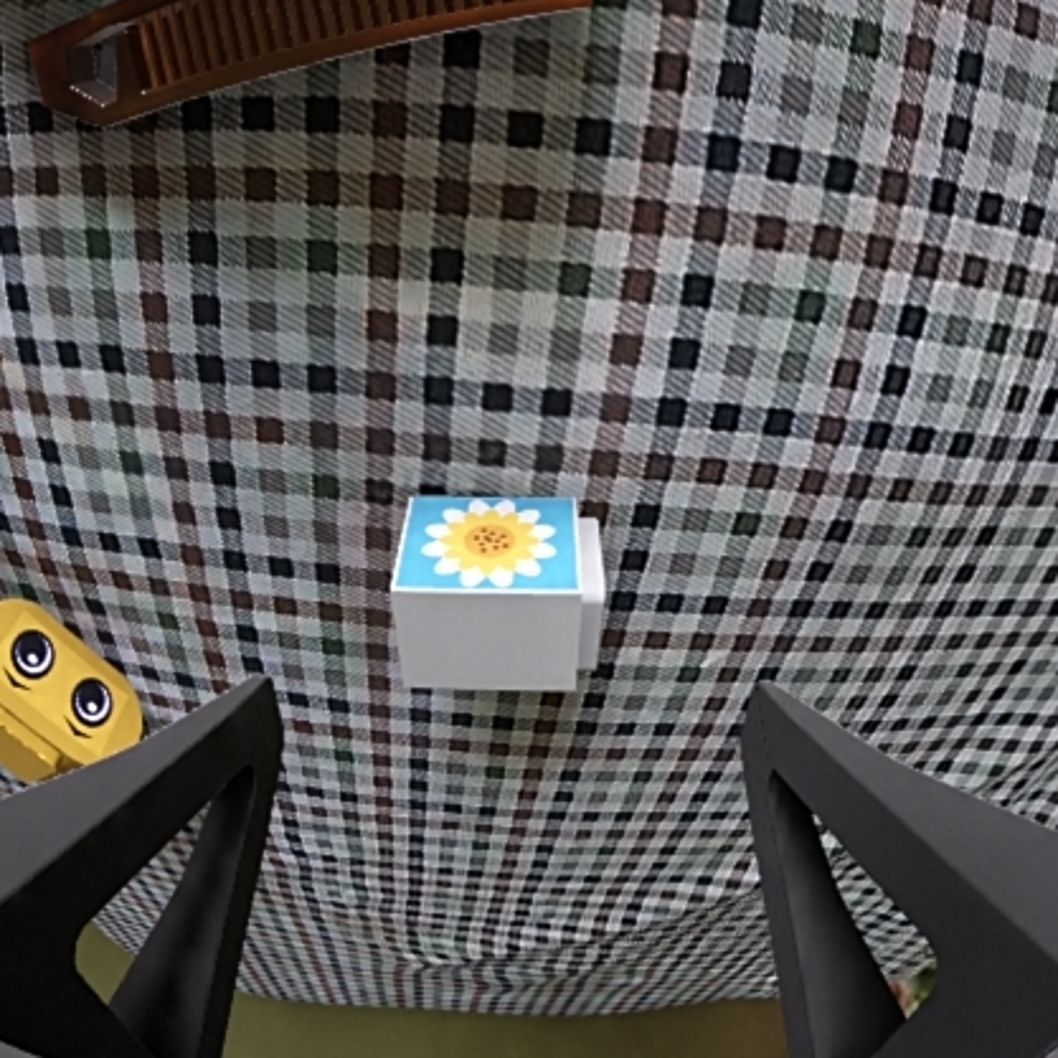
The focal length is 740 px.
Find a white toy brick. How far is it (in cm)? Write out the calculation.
Position in the image: (526, 615)
Opposite edges: (390, 593), (606, 593)
Size in pixels = 606 - 390 = 216 px
Real size: about 4.4 cm
Distance = focal length * real size / size in pixels = 740 * 4.4 / 216 = 15.1 cm
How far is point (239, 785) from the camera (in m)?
0.095
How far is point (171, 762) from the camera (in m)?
0.072
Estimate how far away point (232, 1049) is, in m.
0.374
